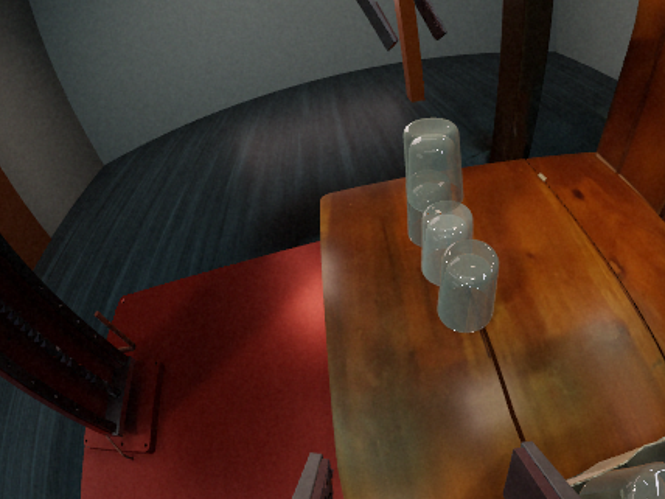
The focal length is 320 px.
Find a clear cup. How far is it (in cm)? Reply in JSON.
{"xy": [463, 277], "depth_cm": 21.3}
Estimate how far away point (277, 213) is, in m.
1.146
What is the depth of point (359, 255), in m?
0.333
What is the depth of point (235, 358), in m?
0.457
